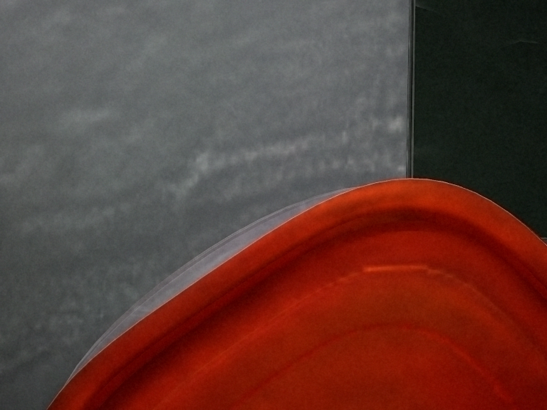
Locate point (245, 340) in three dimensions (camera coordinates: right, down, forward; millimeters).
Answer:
(-7, 36, 575)

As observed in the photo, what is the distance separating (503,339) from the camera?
1.848 feet

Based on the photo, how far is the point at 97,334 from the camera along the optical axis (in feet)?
2.10

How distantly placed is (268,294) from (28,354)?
3.70 inches

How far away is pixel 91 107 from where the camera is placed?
0.67m

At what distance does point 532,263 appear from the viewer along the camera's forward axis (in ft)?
1.86

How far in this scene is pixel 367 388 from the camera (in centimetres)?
56.4

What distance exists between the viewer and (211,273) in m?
0.58

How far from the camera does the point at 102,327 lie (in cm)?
64.0

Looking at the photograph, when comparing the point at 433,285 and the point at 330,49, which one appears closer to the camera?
the point at 433,285

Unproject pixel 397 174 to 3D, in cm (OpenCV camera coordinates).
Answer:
(3.7, -0.9, 64.7)

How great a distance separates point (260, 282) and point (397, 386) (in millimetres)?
48

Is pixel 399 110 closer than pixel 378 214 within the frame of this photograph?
No

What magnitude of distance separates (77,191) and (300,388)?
126mm

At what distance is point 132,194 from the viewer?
0.66m

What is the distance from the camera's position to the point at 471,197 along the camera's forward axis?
57.7 centimetres

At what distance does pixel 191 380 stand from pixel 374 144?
0.377ft

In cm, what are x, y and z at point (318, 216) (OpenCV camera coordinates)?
(1.2, 0.3, 58.2)

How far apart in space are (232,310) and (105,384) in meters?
0.04

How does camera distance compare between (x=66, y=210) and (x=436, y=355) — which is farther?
(x=66, y=210)
